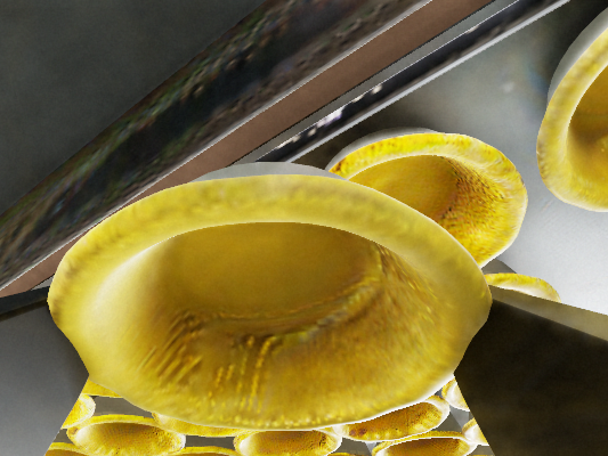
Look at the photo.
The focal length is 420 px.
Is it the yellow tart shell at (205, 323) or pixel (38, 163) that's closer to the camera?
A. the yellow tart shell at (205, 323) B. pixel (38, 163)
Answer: A. the yellow tart shell at (205, 323)
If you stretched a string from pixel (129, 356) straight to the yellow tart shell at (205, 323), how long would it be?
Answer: 1.7 centimeters.
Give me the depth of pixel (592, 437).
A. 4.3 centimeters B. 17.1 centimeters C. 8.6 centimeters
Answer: A. 4.3 centimeters
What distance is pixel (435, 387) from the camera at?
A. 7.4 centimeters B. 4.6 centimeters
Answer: A. 7.4 centimeters
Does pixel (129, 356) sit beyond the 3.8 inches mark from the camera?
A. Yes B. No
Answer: B. No
